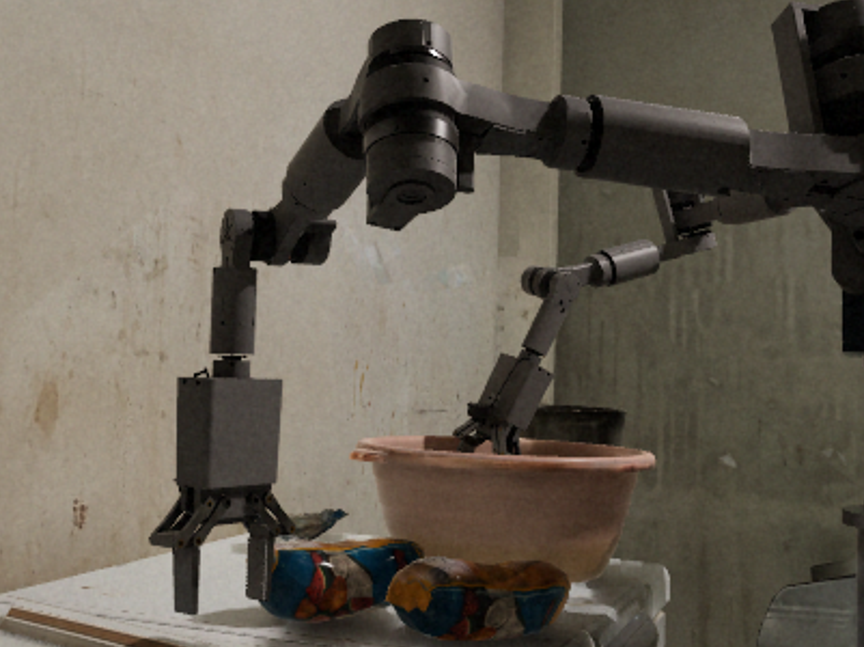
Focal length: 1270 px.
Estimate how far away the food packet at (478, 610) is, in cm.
125.4
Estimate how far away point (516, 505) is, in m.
1.582
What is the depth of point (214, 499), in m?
1.081
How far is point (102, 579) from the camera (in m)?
1.562
